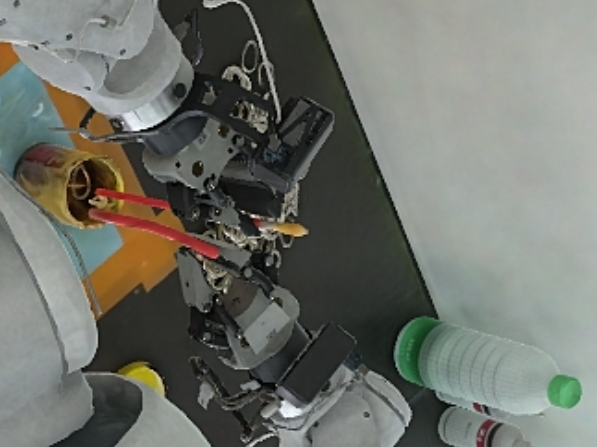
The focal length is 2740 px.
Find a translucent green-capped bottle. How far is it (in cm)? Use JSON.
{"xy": [477, 375], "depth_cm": 257.9}
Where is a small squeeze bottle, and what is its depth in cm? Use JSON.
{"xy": [479, 436], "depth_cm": 268.8}
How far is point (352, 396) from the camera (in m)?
2.29
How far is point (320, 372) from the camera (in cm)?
215.3
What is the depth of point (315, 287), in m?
2.60
